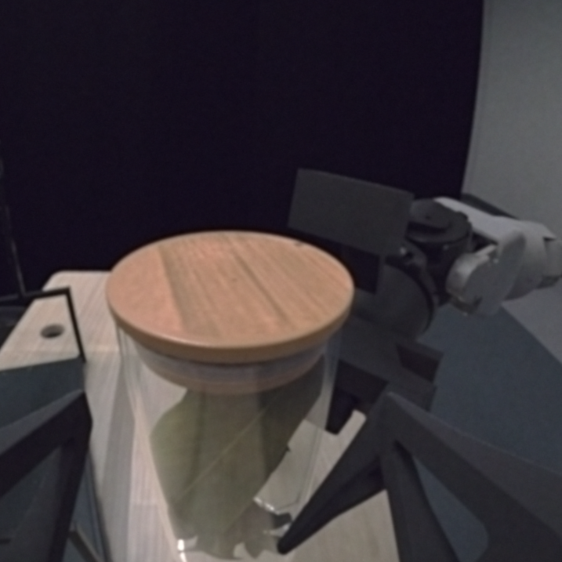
Kindly provide the distance between the surface at [358, 15] and the surface at [425, 73]. In centimeters, please. A rough figure will do.
Around 41 cm, point to point.

Checking: how far is the surface at [170, 248] from my camera right now, in centimeters? A rough figure will do.
It's roughly 12 cm from the lens.

Work out whether the surface at [425, 73] or the surface at [215, 38] is the more distant one.
The surface at [425, 73] sits farther back.

distance from the surface at [215, 38] to the surface at [422, 511], in centimeters? A rough figure will do.
Just about 162 cm.

Looking at this photo, what's the depth of the surface at [358, 15], in centimeters? A rough figure will do.
Roughly 142 cm from the viewpoint.

